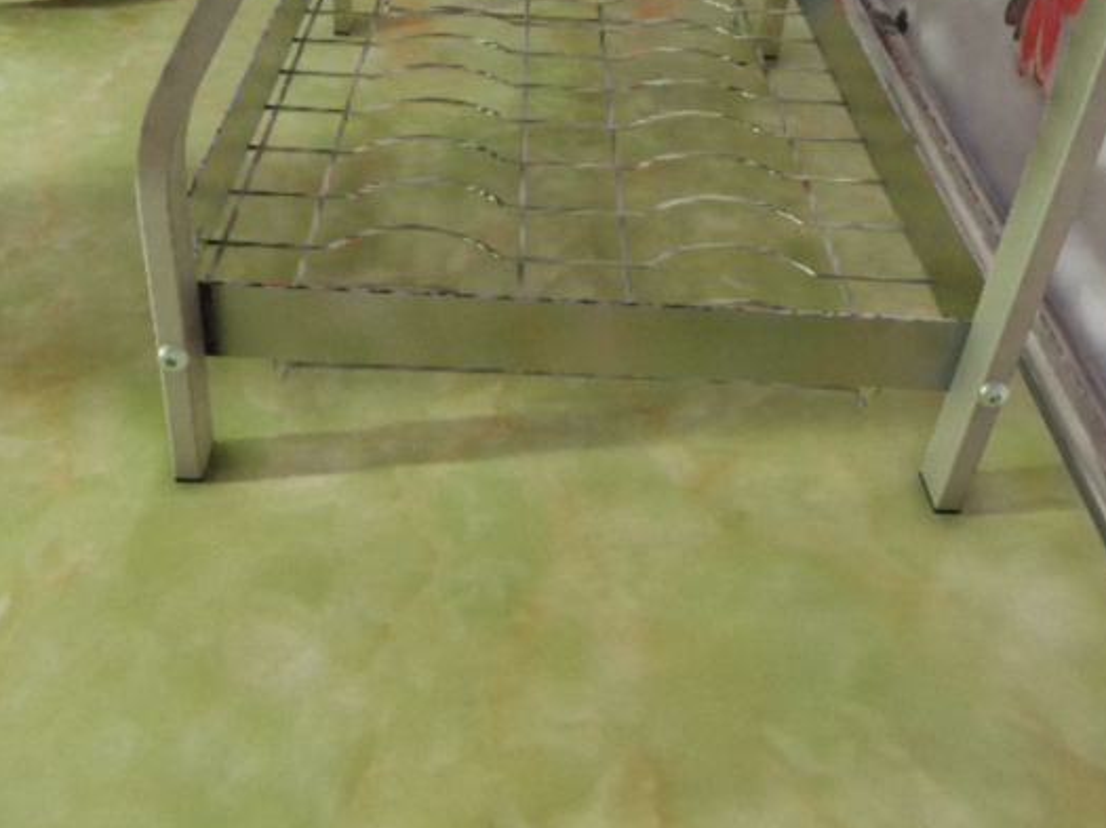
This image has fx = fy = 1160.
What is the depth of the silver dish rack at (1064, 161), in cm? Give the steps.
True size: about 26.6 cm
Edge pixels: (137, 173), (1090, 173)
Size in pixels = 1090 - 137 = 953 px
Distance = focal length * true size / size in pixels = 1160 * 26.6 / 953 = 32.4 cm
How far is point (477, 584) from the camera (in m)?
0.369
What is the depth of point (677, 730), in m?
0.332
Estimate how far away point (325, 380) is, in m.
0.444
